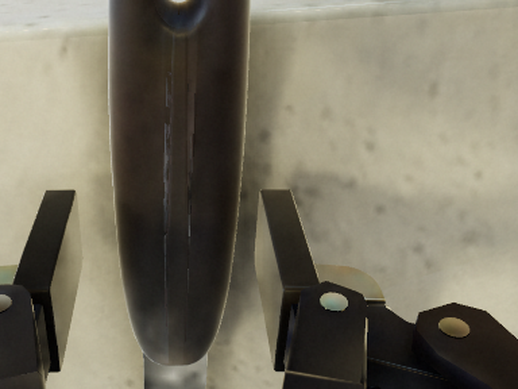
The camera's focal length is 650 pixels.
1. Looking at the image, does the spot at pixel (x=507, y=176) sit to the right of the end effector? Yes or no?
yes
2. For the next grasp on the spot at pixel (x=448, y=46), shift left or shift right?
right
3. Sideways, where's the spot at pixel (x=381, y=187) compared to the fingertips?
5.4 centimetres to the right
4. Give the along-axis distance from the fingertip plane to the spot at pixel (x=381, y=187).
about 1.2 centimetres
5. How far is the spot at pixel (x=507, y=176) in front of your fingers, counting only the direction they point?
about 1.3 centimetres
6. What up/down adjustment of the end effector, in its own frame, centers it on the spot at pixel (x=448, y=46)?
4.0 centimetres up
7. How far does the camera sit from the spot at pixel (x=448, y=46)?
about 14.5 centimetres
